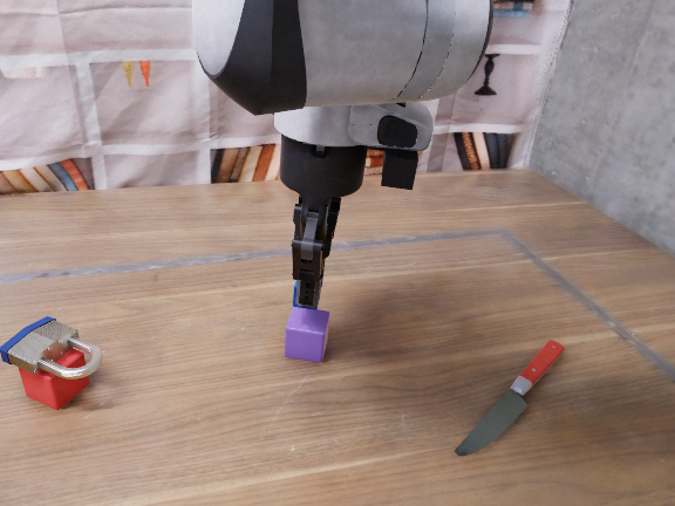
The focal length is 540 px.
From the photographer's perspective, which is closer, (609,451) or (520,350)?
(609,451)

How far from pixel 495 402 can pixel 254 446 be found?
0.243m

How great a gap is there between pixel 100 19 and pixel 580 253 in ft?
2.633

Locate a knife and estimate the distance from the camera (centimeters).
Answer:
(545, 361), 58.6 centimeters

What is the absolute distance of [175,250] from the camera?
0.748 m

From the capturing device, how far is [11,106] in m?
0.778

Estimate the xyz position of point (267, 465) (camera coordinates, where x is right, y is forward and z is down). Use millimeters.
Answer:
(-60, 455, 182)

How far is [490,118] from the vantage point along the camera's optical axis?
3.600 ft

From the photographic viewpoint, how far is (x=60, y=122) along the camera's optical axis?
0.816m

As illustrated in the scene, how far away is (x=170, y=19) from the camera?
81.5 cm

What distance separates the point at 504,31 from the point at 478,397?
0.758 meters

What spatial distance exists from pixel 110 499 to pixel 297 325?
0.231 m

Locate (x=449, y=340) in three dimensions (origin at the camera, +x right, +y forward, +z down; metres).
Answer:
(0.128, 0.624, 0.101)

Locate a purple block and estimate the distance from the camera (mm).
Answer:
(306,329), 553 mm

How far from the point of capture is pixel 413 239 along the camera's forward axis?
0.831 meters

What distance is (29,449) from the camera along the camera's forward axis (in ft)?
1.464

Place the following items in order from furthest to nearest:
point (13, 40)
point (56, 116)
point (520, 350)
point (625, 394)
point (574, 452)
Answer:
point (56, 116)
point (13, 40)
point (520, 350)
point (625, 394)
point (574, 452)

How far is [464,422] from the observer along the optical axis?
51.7 centimetres

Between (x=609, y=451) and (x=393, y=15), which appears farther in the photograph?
(x=609, y=451)
